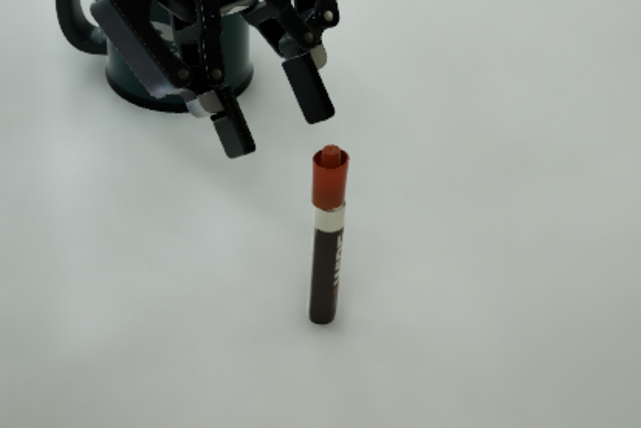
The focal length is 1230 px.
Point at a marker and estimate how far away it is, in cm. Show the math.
Pixel: (332, 247)
Opposite edges: (309, 261), (340, 263)
Span in the image = √((340 - 309)² + (263 - 261)²) = 31 px
Actual span ≈ 1.7 cm
Distance = focal length × actual span / span in the image = 1230 × 1.7 / 31 = 67.5 cm
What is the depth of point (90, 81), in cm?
87.2
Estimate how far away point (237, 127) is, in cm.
63.5
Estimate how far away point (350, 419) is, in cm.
65.4
